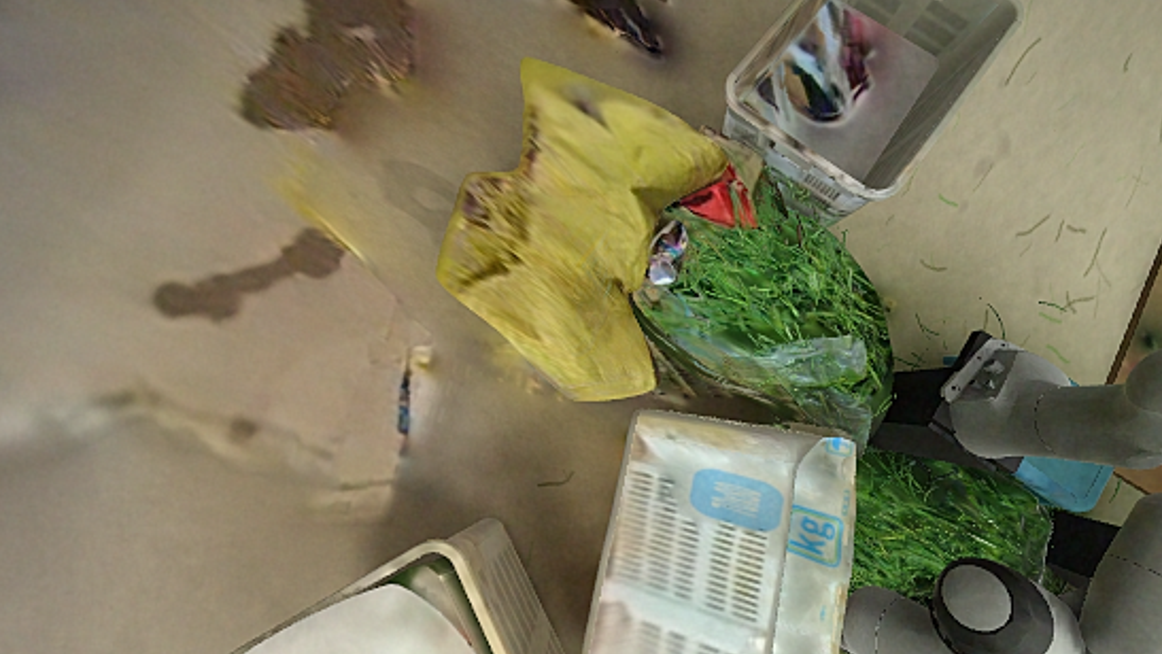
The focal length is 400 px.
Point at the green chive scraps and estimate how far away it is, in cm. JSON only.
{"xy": [772, 298], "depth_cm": 84.9}
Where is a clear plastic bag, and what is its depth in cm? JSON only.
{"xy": [831, 347], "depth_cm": 76.8}
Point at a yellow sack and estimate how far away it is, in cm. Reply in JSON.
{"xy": [581, 196], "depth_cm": 88.1}
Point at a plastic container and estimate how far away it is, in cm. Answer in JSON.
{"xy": [810, 599], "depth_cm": 58.2}
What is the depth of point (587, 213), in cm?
87.1
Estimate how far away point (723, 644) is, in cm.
60.9
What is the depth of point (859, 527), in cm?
100.2
